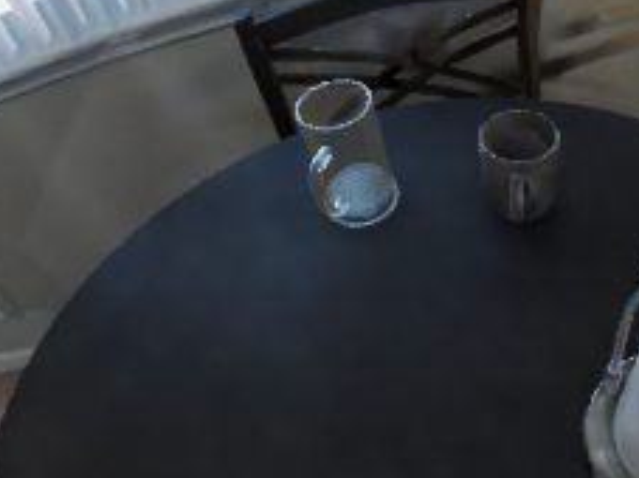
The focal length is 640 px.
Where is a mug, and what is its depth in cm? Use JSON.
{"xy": [524, 164], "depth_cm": 63.9}
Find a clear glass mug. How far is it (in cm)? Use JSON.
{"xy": [344, 161], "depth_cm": 70.1}
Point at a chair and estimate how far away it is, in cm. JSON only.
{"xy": [260, 57], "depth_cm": 94.3}
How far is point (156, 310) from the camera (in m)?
0.763
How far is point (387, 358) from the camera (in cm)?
65.1
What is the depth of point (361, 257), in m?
0.747
